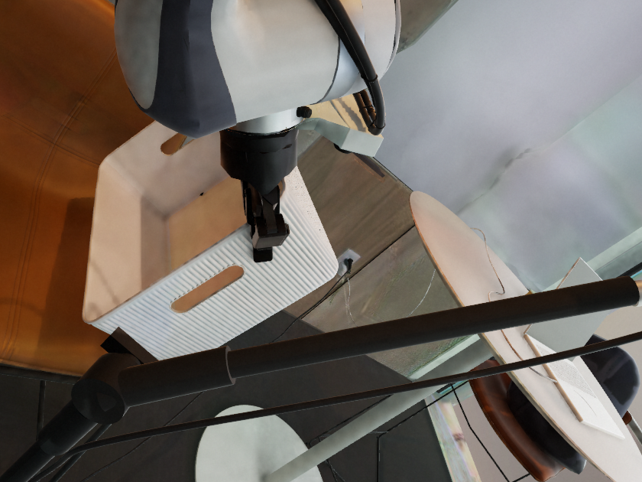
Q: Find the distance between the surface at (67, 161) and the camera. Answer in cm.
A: 88.3 cm
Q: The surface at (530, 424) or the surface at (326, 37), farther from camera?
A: The surface at (530, 424)
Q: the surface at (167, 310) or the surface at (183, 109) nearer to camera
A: The surface at (183, 109)
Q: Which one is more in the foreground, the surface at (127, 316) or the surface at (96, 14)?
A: The surface at (127, 316)
